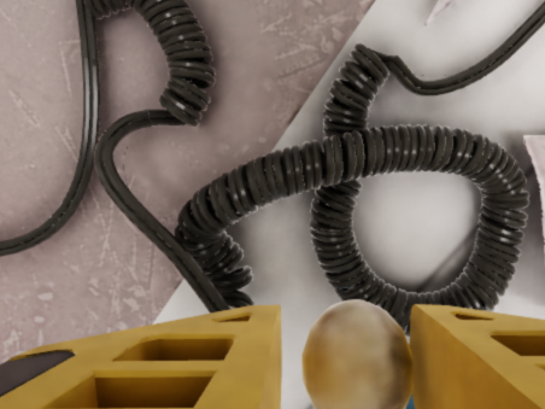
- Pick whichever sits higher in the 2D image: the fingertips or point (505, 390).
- the fingertips
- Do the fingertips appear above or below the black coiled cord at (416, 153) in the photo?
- below
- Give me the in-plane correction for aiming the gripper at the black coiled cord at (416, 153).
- 2.2 cm to the right; 2.0 cm up
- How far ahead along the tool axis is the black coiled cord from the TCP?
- 4.6 cm
